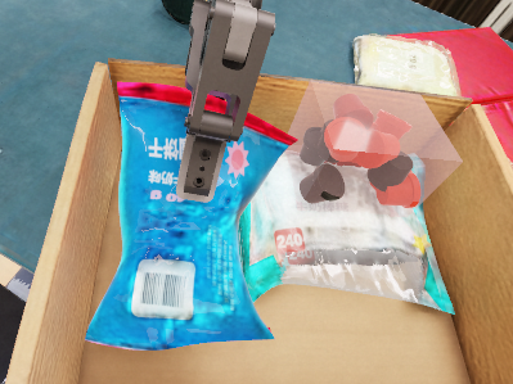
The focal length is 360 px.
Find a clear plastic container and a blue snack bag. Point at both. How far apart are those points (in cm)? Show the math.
Clear plastic container: pixel (363, 131), depth: about 27.9 cm
Blue snack bag: pixel (185, 266), depth: about 21.7 cm
Difference across the image: about 15.8 cm
Depth difference = 27.9 - 21.7 = 6.2 cm
Distance = sqrt(difference across the image^2 + depth difference^2) = sqrt(15.8^2 + 6.2^2) = 17.0 cm
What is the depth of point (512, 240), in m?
0.299
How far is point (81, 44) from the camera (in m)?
0.481
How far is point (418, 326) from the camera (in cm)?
34.2
